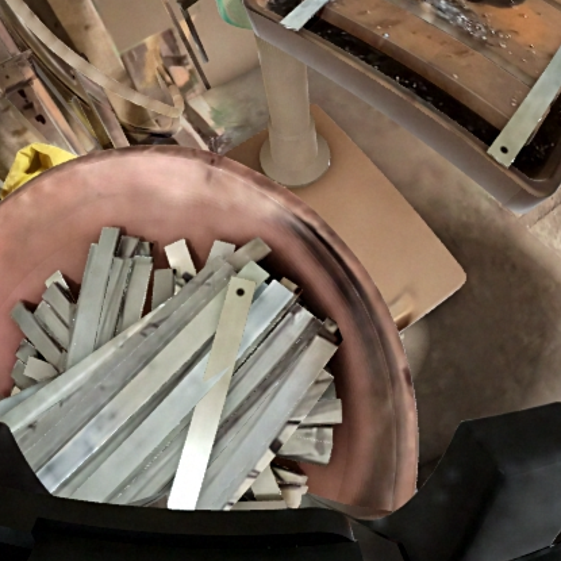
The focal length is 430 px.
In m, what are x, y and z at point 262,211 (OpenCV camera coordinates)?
(-0.014, -0.055, 0.345)

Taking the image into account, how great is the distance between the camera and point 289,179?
1.096 metres

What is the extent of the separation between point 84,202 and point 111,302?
98 mm

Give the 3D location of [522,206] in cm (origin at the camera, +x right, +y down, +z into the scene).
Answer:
(19.2, -5.3, 30.2)

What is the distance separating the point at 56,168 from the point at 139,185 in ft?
0.261

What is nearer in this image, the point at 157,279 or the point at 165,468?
the point at 165,468

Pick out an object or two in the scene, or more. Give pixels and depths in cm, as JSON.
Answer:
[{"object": "drill press work tray", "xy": [460, 107], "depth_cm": 32.2}, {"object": "metal strip", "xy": [225, 467], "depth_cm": 29.6}]

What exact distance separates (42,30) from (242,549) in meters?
0.963

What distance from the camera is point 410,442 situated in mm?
257

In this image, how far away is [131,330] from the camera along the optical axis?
0.339 metres

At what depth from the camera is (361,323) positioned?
11.88 inches

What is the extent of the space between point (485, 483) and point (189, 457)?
0.285 meters

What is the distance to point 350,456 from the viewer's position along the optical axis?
12.23 inches

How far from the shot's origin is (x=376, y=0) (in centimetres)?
34.2

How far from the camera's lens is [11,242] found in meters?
0.355

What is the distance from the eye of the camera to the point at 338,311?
0.325m

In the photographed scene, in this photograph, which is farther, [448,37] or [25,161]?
[25,161]
